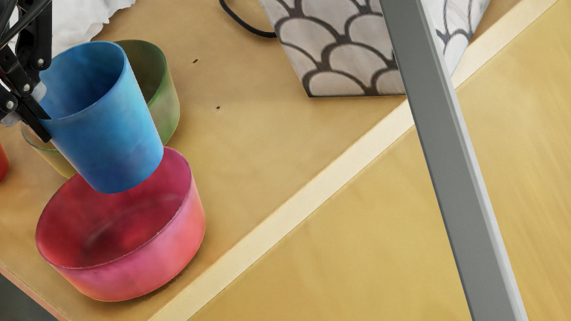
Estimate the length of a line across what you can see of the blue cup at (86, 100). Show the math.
Physical span ~ 10.4 cm
Opposite edges: (66, 50), (124, 190)
Span in the image = sqrt((124 - 66)**2 + (190 - 50)**2) = 152 px
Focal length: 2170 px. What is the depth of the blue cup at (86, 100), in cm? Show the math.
Depth = focal length * physical span / span in the image = 2170 * 10.4 / 152 = 148.5 cm
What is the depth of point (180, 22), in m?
1.712
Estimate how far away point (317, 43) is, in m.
1.517
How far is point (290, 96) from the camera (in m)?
1.575
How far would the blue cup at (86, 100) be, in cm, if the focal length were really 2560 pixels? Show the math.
Depth = focal length * physical span / span in the image = 2560 * 10.4 / 152 = 175.2 cm
